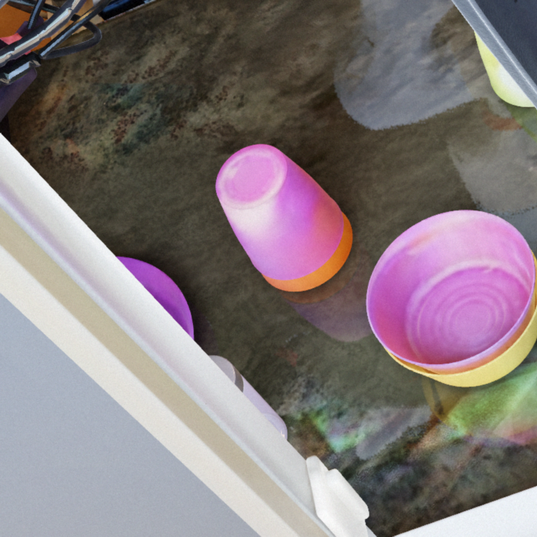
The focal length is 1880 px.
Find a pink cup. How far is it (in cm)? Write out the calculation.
Pixel: (261, 201)
Edge pixels: (225, 162), (324, 264)
Span in the image = √((324 - 225)² + (264 - 162)²) = 142 px
Physical span ≈ 10.3 cm
Distance = focal length × physical span / span in the image = 1880 × 10.3 / 142 = 136.4 cm
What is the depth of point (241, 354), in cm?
137.1
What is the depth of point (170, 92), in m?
1.527
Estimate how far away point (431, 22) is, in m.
1.462
